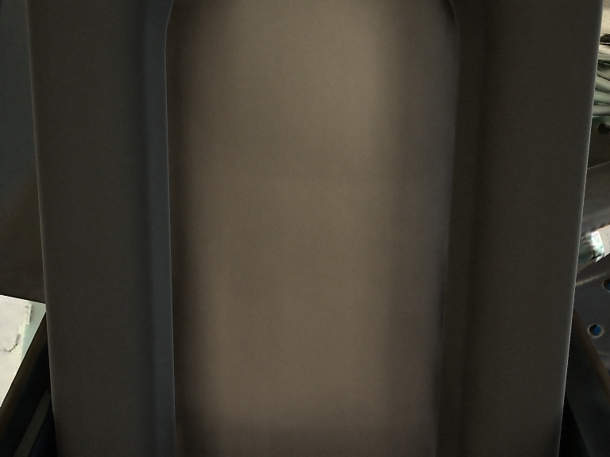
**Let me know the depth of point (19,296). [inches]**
Depth: 13.1 inches.

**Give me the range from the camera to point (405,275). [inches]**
It's 3.7 inches away.

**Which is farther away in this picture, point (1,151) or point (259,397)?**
Point (1,151) is the more distant one.

